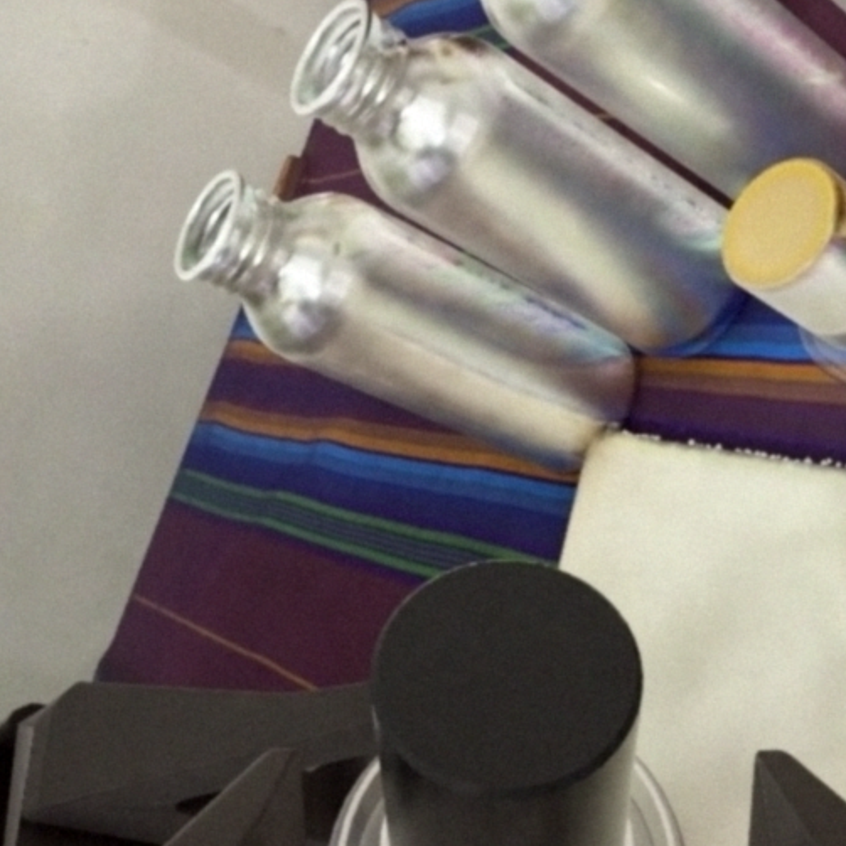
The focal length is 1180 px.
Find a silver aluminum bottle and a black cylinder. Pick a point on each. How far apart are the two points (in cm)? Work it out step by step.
Silver aluminum bottle: pixel (607, 228), depth ≈ 34.5 cm
Black cylinder: pixel (491, 712), depth ≈ 11.5 cm
Gap in the image plane ≈ 6.3 cm
Depth gap = 34.5 - 11.5 = 23.0 cm
Straight-line distance = √(gap in the image plane² + depth gap²) = √(6.3² + 23.0²) = 23.8 cm
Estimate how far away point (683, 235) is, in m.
0.360
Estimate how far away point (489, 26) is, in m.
0.597
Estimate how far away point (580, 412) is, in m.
0.386
